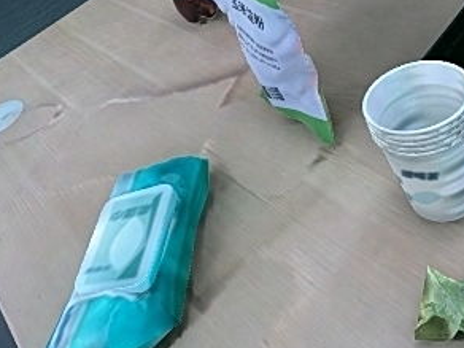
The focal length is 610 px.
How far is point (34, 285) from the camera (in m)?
0.555
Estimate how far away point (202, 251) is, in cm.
51.1
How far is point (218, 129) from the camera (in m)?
0.635
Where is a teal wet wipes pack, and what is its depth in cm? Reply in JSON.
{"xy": [134, 301], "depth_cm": 43.8}
